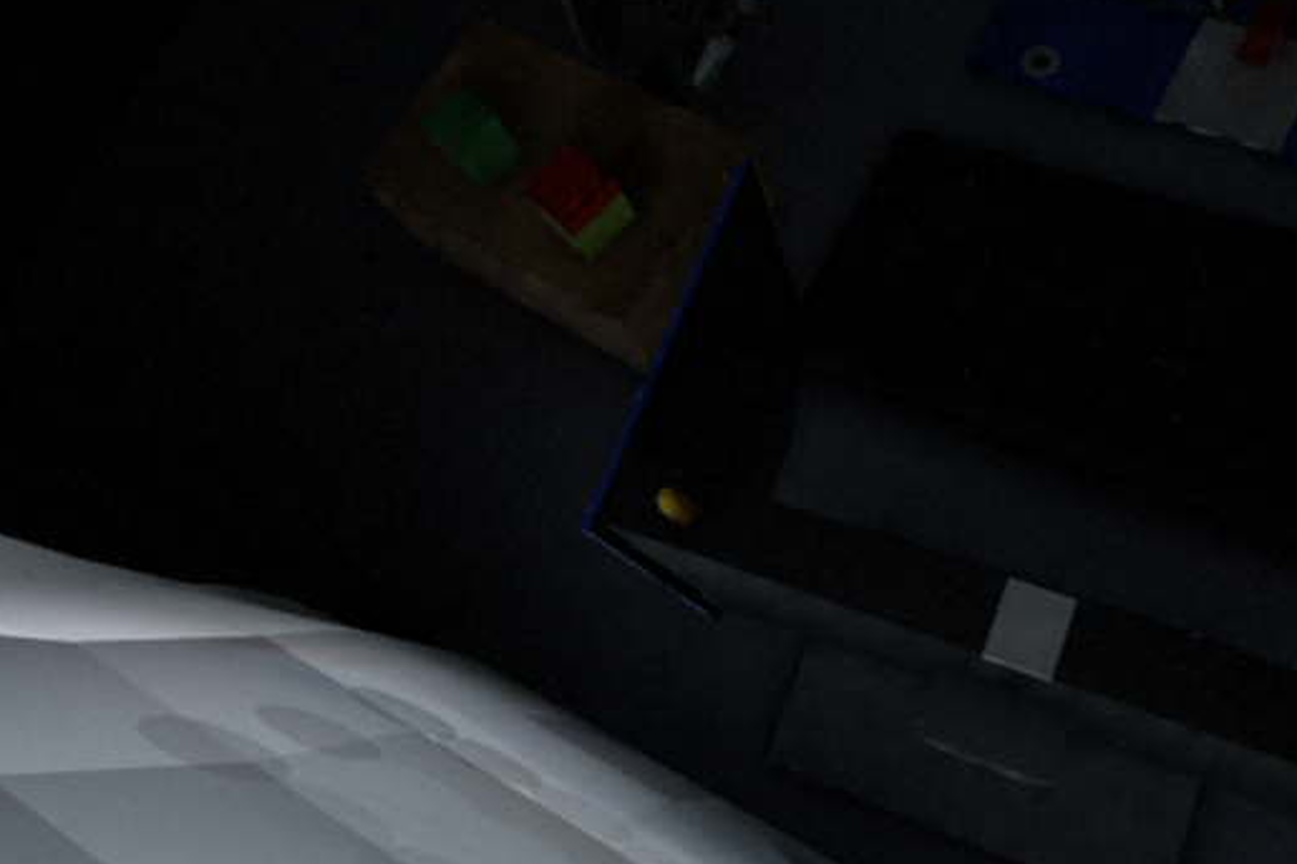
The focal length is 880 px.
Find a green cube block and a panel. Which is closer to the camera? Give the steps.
Green cube block: pixel (479, 159), depth ~ 43.5 cm
Panel: pixel (713, 386), depth ~ 30.8 cm
Compare the depths: 30.8 < 43.5
Closer to the camera: panel
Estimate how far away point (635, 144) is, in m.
0.439
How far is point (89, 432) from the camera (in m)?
0.553
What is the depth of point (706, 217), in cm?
42.9
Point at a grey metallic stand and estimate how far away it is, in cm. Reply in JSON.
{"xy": [988, 711], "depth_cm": 27.5}
